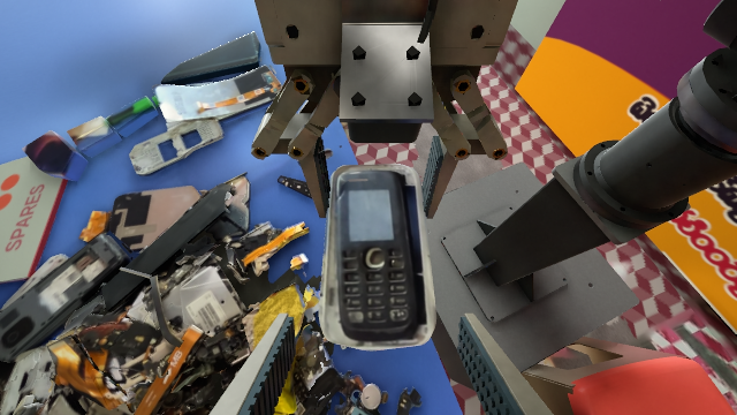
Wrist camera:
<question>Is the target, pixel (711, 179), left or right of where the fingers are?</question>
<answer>right</answer>
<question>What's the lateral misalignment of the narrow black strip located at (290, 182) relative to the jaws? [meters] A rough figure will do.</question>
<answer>left: 0.10</answer>
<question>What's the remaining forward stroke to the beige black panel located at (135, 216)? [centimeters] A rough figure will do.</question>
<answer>17</answer>
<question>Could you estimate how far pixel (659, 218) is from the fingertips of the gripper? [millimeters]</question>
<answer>436</answer>
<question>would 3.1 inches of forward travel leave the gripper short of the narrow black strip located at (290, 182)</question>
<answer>yes</answer>
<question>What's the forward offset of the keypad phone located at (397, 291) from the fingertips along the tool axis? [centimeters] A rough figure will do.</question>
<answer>2</answer>
